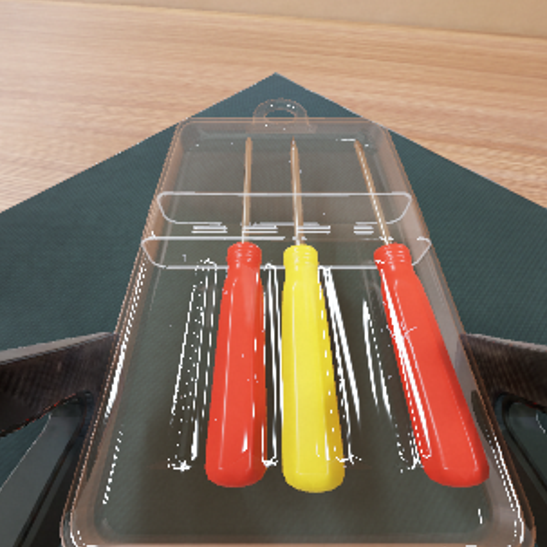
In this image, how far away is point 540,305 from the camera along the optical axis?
0.099 metres

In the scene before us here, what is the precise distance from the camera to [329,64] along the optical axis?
317 millimetres

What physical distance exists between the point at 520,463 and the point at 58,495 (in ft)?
0.248

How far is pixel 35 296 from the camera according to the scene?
0.328ft

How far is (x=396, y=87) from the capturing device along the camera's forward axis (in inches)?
11.60

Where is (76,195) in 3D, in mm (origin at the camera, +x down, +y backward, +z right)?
(-33, -119, -78)

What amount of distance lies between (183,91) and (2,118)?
169mm

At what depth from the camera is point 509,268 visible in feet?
0.345

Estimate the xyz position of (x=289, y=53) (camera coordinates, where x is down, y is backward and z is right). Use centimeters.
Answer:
(-26.2, -32.9, 1.7)

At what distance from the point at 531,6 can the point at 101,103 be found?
0.491 meters

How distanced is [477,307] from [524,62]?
39.1 centimetres

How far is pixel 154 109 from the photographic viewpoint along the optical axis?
278 mm

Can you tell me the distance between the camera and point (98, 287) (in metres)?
0.102

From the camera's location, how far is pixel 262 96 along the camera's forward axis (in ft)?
0.497

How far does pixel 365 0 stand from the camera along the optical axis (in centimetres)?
34.7

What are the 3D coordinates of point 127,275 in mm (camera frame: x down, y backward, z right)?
(-2, -104, -48)
